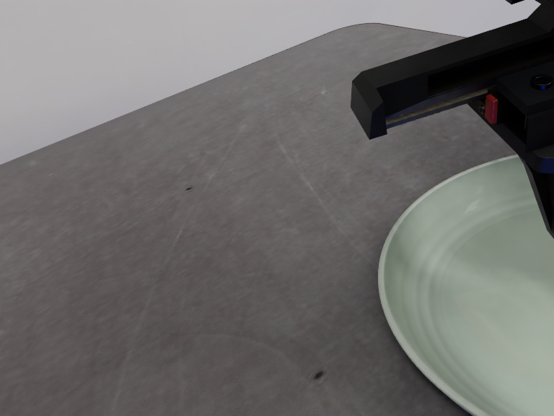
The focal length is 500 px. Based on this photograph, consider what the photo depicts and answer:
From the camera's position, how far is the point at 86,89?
2.100 feet

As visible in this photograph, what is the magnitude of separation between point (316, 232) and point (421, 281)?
9.1 centimetres

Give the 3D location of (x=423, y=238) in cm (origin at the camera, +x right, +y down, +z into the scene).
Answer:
(8.2, 1.7, 27.6)

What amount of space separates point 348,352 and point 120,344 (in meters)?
0.14

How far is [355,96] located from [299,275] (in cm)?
17.9

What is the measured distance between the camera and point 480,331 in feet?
0.74

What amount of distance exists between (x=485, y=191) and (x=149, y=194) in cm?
28.2

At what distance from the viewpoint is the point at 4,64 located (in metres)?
0.59

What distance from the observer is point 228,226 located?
366mm

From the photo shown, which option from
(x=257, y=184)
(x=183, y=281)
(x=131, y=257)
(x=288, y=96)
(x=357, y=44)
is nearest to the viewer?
(x=183, y=281)

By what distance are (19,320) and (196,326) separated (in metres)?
0.14

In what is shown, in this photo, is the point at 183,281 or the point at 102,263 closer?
the point at 183,281

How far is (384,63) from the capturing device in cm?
56.6

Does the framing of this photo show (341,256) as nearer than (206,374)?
No

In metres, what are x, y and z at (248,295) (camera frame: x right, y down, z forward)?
(-0.017, 0.052, 0.297)

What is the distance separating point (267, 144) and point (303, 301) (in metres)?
0.22

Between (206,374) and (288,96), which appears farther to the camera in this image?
(288,96)

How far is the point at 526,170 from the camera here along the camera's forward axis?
0.583 feet

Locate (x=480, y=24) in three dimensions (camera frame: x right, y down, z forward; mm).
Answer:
(358, -324, 862)

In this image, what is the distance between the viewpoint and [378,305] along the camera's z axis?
10.27 inches

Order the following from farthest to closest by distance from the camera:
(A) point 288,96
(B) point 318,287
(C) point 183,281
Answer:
1. (A) point 288,96
2. (C) point 183,281
3. (B) point 318,287

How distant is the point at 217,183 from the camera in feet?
1.40

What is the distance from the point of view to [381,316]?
0.25m
